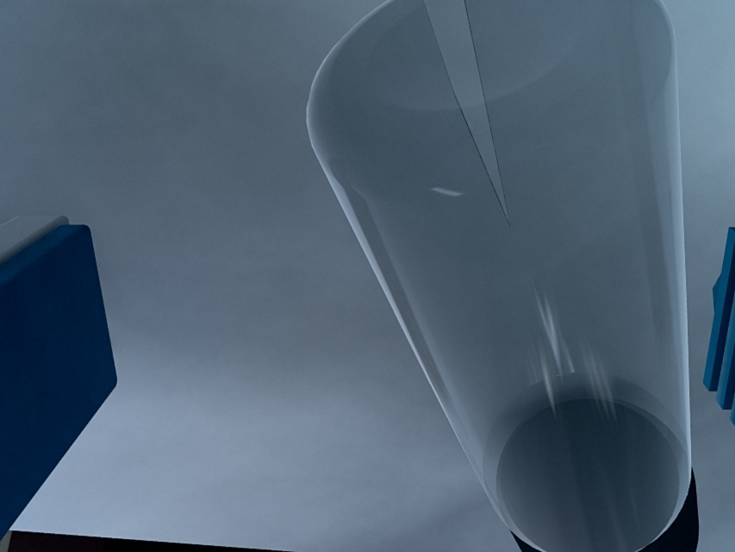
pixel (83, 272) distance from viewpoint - 82 mm
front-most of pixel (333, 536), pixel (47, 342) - Pixel (47, 342)
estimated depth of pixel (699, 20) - 153 mm
